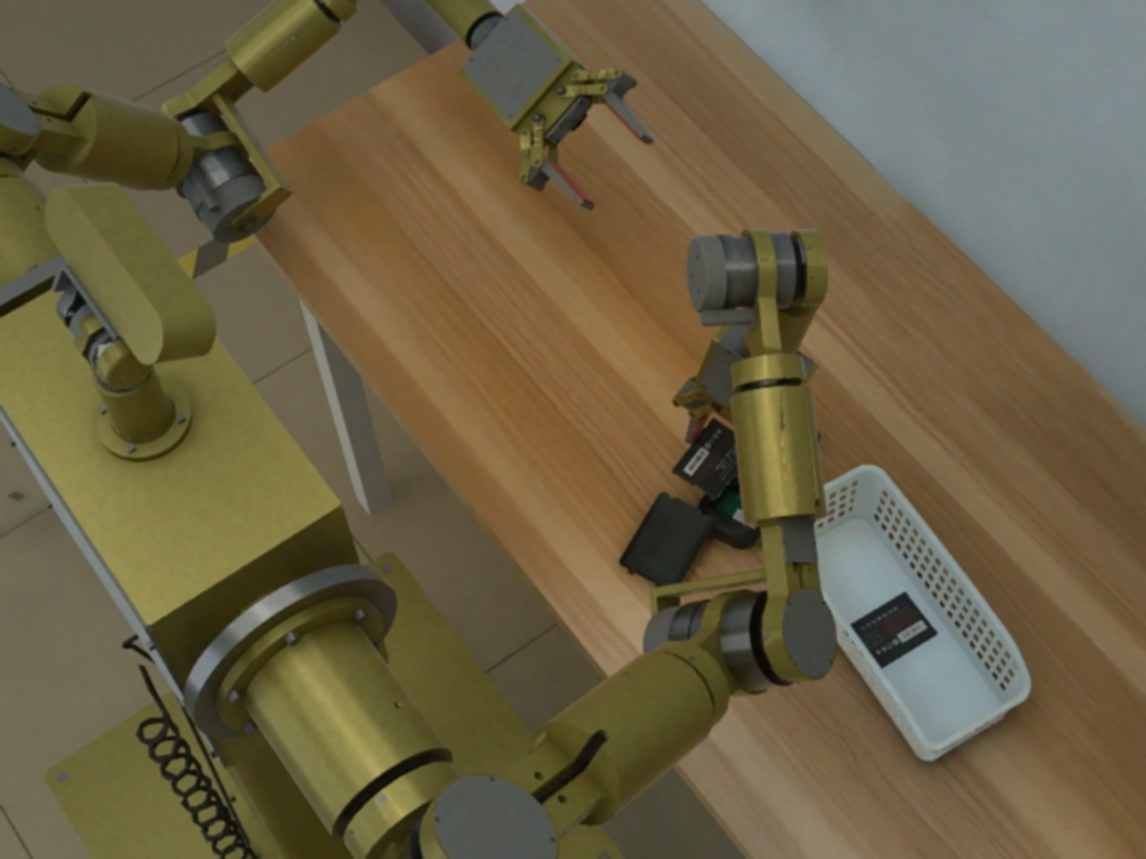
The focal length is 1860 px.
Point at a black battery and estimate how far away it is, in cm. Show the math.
Pixel: (702, 469)
Edge pixels: (692, 444), (734, 475)
Size in the image = sqrt((734 - 692)^2 + (475 - 444)^2) = 52 px
Physical size: about 5.2 cm
Distance from the camera = focal length * physical size / size in the image = 1860 * 5.2 / 52 = 186.0 cm
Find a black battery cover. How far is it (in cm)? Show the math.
Pixel: (667, 551)
Edge pixels: (645, 578), (689, 504)
Size in the image = sqrt((689 - 645)^2 + (578 - 504)^2) = 86 px
Physical size: about 8.6 cm
Distance from the camera = focal length * physical size / size in the image = 1860 * 8.6 / 86 = 186.0 cm
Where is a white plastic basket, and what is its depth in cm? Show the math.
Pixel: (916, 689)
Edge pixels: (844, 650), (960, 568)
Size in the image = sqrt((960 - 844)^2 + (650 - 568)^2) = 142 px
Physical size: about 14.2 cm
Distance from the camera = focal length * physical size / size in the image = 1860 * 14.2 / 142 = 186.0 cm
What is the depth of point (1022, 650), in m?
1.78
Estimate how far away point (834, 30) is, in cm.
198.5
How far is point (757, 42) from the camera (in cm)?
214.5
